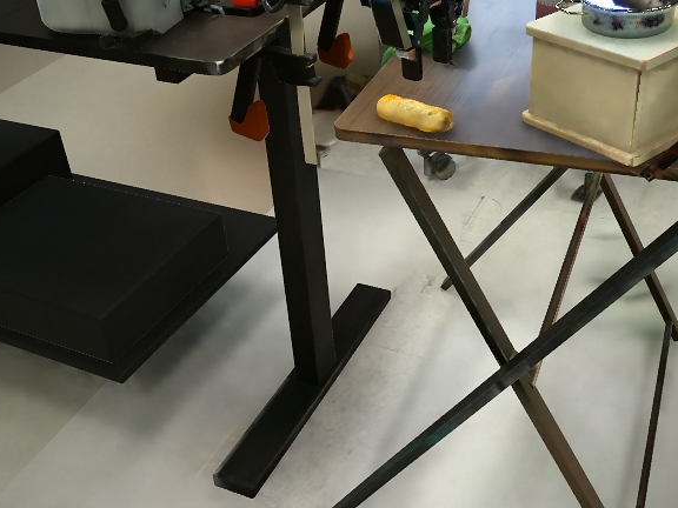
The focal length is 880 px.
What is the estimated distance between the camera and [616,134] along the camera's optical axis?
34.84 inches

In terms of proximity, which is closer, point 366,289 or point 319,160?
point 366,289

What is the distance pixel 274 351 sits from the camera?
1779mm

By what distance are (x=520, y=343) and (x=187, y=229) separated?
0.685m

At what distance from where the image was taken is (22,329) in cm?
160.9

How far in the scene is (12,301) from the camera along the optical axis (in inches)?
61.95

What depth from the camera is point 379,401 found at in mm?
1637

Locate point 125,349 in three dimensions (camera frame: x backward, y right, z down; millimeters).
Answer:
(-1543, -373, 168)

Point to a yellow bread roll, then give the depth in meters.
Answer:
(436, 119), 0.959 meters

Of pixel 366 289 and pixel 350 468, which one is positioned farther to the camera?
pixel 366 289

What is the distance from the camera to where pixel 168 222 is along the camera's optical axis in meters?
1.707

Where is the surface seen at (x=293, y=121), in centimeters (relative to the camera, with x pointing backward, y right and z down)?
(-135.4, -7.0, -20.3)

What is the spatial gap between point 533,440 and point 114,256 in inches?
32.27

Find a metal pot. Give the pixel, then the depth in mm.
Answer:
(598,26), 872 mm

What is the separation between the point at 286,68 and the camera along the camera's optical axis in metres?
1.159

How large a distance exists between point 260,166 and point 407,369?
0.919 metres

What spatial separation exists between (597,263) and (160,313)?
950 mm

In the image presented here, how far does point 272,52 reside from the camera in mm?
1156

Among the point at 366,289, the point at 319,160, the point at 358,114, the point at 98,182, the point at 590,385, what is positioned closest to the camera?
the point at 358,114
